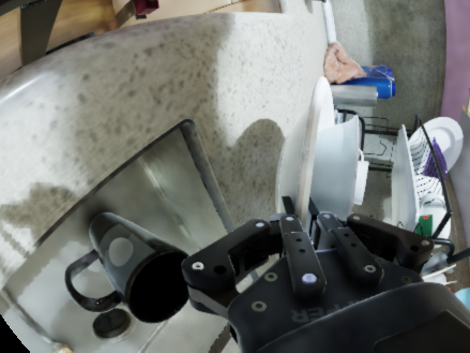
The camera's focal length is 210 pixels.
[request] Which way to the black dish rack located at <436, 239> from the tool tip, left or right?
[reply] Right.
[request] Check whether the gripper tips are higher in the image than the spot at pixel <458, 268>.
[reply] Yes.
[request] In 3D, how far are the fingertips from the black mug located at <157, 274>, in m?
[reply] 0.191 m.
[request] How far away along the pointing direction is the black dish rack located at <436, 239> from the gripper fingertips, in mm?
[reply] 81 mm.
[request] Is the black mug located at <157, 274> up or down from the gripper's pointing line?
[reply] Down.
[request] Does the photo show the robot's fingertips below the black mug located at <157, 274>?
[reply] No.
